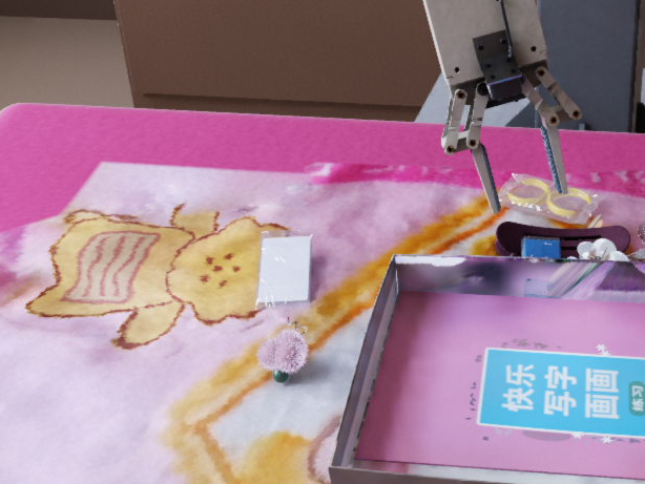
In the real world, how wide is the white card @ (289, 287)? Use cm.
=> 4.4 centimetres.
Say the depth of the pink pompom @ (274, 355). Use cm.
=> 86.8 centimetres.
